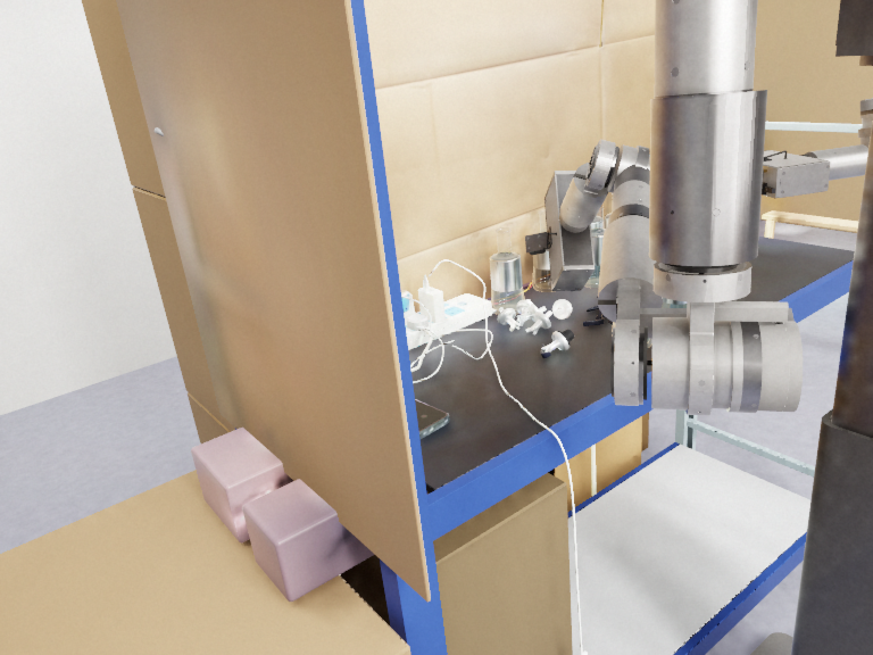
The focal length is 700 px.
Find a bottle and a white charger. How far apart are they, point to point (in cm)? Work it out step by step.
Bottle: pixel (500, 270), depth ≈ 124.3 cm
White charger: pixel (432, 298), depth ≈ 117.3 cm
Difference across the image ≈ 13.2 cm
Depth difference = 124.3 − 117.3 = 7.0 cm
Total distance = √(difference across the image² + depth difference²) = √(13.2² + 7.0²) = 14.9 cm
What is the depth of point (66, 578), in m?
0.90
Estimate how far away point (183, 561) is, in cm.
90.4
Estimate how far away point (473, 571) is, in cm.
89.9
